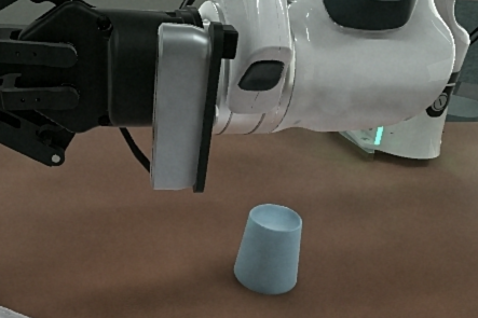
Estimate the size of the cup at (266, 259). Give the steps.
Physical size ≈ 10.2 cm
Endpoints: (263, 293), (273, 205)
Size in the image = √((273 - 263)² + (293 - 205)²) = 89 px
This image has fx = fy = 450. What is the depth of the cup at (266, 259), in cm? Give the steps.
Distance from the camera = focal length · physical size / size in the image = 450 · 10.2 / 89 = 51.6 cm
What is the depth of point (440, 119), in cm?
83.4
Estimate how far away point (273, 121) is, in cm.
29.4
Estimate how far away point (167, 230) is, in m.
0.607
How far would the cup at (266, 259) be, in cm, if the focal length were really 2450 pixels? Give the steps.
Distance from the camera = focal length · physical size / size in the image = 2450 · 10.2 / 89 = 280.8 cm
